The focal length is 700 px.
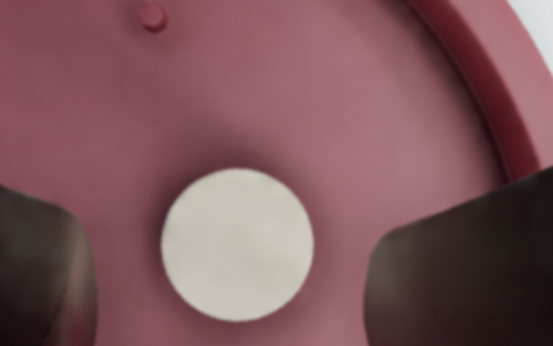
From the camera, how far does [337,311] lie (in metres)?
0.10

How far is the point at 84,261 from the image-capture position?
0.242 ft

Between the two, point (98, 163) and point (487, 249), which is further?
point (98, 163)

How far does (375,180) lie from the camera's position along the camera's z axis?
0.10 metres

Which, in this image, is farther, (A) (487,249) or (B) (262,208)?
(B) (262,208)

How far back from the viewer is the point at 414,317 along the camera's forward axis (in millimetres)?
62

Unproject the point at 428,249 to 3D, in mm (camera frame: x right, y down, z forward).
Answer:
(12, 6, 58)

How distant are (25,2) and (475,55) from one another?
0.210 ft

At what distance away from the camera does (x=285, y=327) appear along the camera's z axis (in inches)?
4.03

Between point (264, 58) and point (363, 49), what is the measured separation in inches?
0.57

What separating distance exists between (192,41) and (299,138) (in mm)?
21

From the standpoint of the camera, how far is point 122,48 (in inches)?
3.96

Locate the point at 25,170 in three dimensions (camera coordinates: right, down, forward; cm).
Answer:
(-3.7, 0.0, 10.0)

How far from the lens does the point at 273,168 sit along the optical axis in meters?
0.10

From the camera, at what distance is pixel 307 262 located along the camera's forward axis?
0.10 m

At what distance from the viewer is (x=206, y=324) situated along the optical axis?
10.2 cm

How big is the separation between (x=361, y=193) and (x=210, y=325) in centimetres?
2.9

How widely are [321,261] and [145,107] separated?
0.03 m

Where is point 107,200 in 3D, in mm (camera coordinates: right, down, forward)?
(-25, 4, 101)

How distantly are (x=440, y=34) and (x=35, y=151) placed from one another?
6.1 centimetres

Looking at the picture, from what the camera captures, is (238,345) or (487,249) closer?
(487,249)
